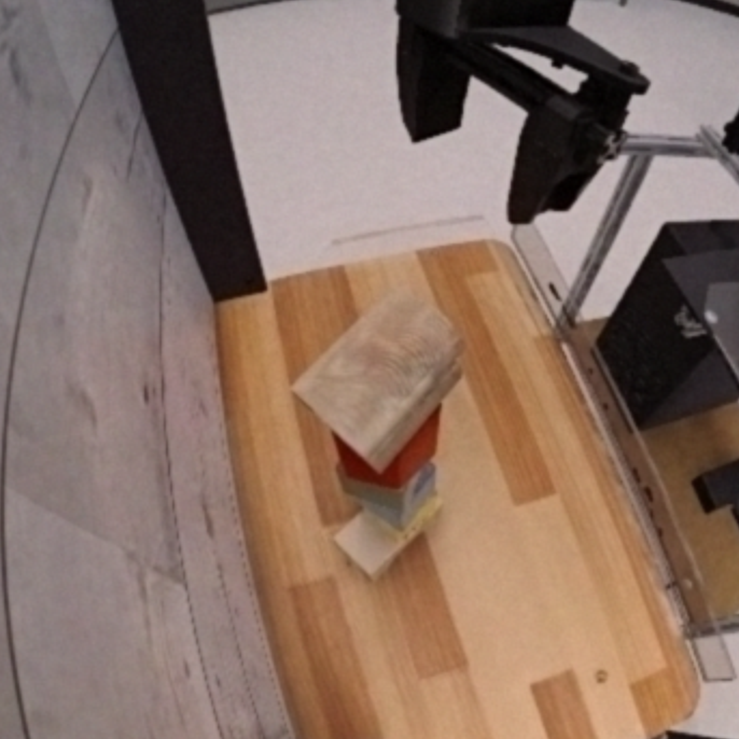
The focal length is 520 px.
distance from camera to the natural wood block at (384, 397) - 14 centimeters.
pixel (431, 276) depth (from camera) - 40 centimeters.
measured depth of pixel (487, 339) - 37 centimeters.
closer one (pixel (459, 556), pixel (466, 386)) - Pixel (459, 556).
